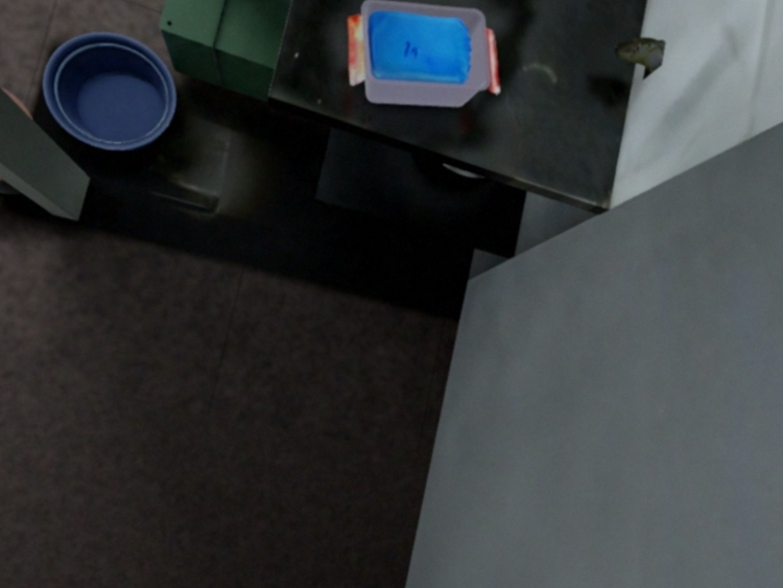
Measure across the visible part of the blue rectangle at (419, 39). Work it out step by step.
Real size: about 9.9 cm
Edges: (417, 81), (421, 14)
Size in pixels = sqrt((421 - 417)^2 + (81 - 14)^2) = 67 px
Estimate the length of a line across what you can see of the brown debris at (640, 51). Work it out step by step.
Real size: about 8.2 cm
Edges: (615, 47), (663, 55)
Size in pixels = sqrt((663 - 615)^2 + (55 - 47)^2) = 49 px
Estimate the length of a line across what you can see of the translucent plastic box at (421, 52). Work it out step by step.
Real size: about 22.7 cm
Edges: (348, 49), (496, 57)
Size in pixels = sqrt((496 - 348)^2 + (57 - 49)^2) = 148 px
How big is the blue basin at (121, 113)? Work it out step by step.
Real size: about 29.3 cm
Edges: (84, 141), (135, 39)
Size in pixels = sqrt((135 - 84)^2 + (141 - 39)^2) = 114 px
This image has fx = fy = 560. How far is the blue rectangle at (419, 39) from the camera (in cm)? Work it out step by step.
Depth = focal length * real size / size in pixels = 560 * 9.9 / 67 = 82.7 cm
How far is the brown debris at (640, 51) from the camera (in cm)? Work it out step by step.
Depth = focal length * real size / size in pixels = 560 * 8.2 / 49 = 93.7 cm
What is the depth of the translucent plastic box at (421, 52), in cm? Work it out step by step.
Depth = focal length * real size / size in pixels = 560 * 22.7 / 148 = 85.9 cm
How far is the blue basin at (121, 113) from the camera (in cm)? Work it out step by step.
Depth = focal length * real size / size in pixels = 560 * 29.3 / 114 = 143.9 cm
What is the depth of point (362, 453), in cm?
164.0
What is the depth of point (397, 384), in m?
1.675
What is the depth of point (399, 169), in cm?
132.5
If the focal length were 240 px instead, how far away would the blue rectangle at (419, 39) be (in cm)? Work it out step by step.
Depth = focal length * real size / size in pixels = 240 * 9.9 / 67 = 35.5 cm
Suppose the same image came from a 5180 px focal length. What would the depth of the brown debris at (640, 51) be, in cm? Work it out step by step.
Depth = focal length * real size / size in pixels = 5180 * 8.2 / 49 = 866.9 cm
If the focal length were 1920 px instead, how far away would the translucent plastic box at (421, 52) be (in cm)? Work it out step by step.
Depth = focal length * real size / size in pixels = 1920 * 22.7 / 148 = 294.5 cm
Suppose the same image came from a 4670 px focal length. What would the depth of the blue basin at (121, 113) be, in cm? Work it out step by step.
Depth = focal length * real size / size in pixels = 4670 * 29.3 / 114 = 1200.3 cm
